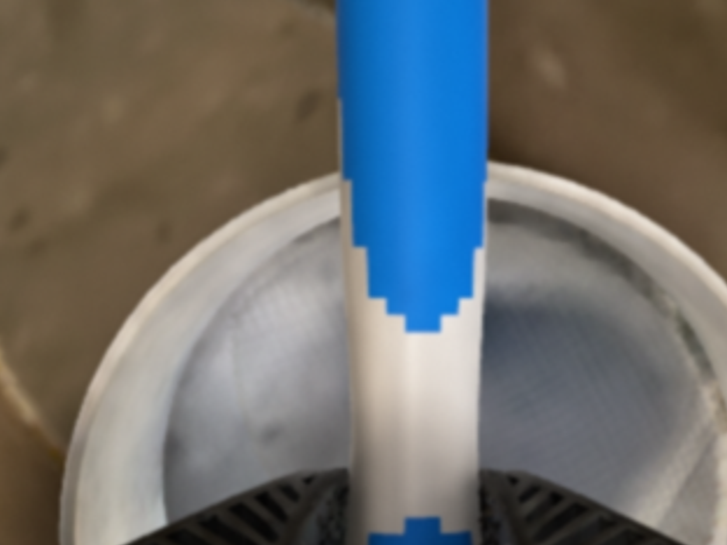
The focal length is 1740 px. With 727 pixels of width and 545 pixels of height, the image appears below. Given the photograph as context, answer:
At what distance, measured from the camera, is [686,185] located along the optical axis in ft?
0.744

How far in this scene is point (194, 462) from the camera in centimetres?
21.2

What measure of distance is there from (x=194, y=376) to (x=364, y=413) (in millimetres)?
59

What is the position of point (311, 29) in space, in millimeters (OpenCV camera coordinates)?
(-7, -32, 230)

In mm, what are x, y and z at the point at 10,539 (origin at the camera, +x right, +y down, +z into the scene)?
(-48, 37, 241)

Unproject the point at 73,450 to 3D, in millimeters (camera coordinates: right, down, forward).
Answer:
(-30, 18, 179)

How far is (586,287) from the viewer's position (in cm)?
20.8

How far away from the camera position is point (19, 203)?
0.235 metres

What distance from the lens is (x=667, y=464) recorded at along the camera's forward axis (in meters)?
0.209

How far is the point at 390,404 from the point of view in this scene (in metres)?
0.154

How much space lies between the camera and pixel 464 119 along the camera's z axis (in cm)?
15.6

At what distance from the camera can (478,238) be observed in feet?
0.515

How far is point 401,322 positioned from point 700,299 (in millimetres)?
45

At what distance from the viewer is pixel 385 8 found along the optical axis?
0.513 feet
